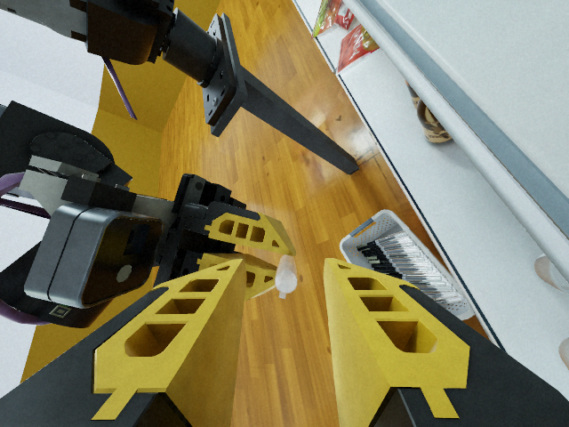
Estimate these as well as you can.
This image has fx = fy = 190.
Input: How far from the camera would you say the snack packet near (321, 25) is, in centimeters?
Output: about 64.5 cm
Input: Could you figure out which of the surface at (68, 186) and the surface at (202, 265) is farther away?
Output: the surface at (202, 265)
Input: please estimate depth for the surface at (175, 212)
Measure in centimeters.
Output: about 14.6 cm
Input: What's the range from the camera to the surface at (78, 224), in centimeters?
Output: about 7.7 cm
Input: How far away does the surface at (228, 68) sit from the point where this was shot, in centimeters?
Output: about 24.8 cm
